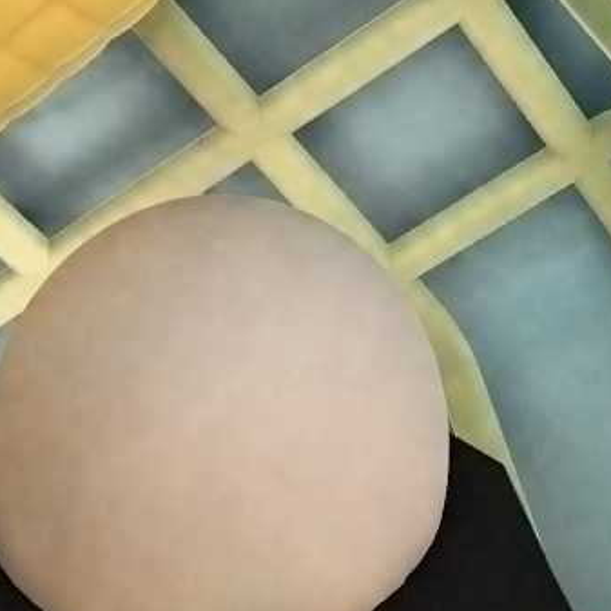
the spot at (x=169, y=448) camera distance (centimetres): 8.3
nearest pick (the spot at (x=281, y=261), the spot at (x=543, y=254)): spot at (x=281, y=261)
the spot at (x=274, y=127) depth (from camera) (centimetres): 14.3
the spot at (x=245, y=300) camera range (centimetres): 8.5
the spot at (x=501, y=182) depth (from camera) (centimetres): 15.4
